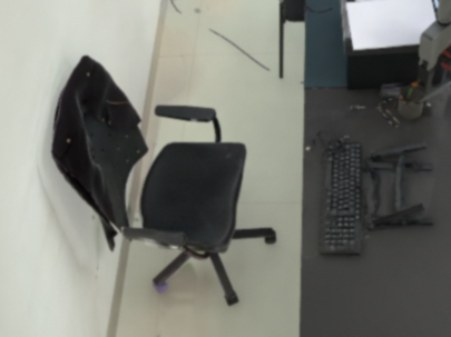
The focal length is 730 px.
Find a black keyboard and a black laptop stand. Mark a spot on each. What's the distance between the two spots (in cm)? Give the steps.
Black keyboard: at (334, 186), depth ≈ 250.4 cm
Black laptop stand: at (399, 216), depth ≈ 236.5 cm
Offset in the image plane ≈ 21.9 cm
Depth offset = 250.4 − 236.5 = 13.9 cm
Total distance = √(offset in the image plane² + depth offset²) = √(21.9² + 13.9²) = 25.9 cm
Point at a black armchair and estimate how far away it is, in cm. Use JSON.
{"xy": [204, 178], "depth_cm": 282.7}
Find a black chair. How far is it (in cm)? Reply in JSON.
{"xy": [297, 1], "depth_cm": 341.0}
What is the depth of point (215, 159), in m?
2.872
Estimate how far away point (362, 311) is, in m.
2.265
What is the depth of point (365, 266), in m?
2.350
